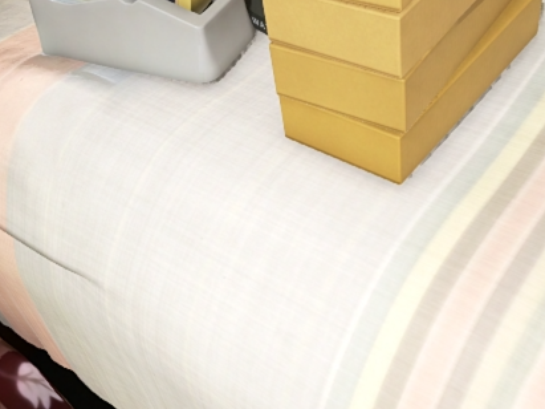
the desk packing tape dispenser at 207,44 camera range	627 mm
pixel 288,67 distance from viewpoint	516 mm
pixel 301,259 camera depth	512 mm
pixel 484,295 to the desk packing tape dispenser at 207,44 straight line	313 mm
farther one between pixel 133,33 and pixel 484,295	pixel 133,33
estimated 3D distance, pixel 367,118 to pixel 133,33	254 mm
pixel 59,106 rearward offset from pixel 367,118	139 mm
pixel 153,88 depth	645 mm
